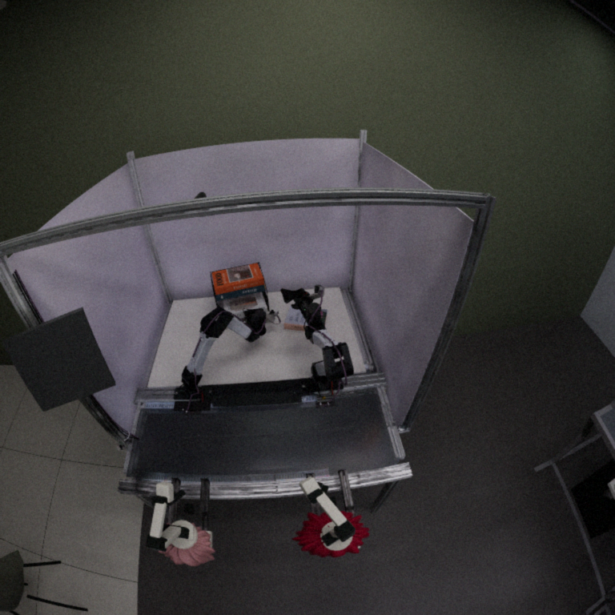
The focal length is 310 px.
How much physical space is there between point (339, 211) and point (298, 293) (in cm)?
67.3

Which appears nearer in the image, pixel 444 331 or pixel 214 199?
pixel 214 199

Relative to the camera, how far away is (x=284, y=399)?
1.377 m

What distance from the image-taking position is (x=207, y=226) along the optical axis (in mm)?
1710

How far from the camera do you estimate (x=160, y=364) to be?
1.522 m

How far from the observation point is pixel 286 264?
1938 mm

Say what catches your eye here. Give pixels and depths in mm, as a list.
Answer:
- orange book (223, 285): 1632 mm

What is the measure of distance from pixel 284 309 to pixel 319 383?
0.615 meters

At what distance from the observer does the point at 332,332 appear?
1.710m

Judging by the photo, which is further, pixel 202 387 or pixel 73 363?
pixel 202 387

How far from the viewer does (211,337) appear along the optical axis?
1.286 m

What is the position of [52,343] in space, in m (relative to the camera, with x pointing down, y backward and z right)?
(0.106, -0.696, -0.739)

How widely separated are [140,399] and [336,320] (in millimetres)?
1144

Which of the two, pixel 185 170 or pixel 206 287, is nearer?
pixel 185 170

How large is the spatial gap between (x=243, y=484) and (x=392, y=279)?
1.024m

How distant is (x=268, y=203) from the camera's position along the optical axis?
578mm

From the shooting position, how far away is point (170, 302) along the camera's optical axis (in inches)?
77.45

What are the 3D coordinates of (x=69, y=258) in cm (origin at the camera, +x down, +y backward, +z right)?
(-18.2, -91.6, -87.8)
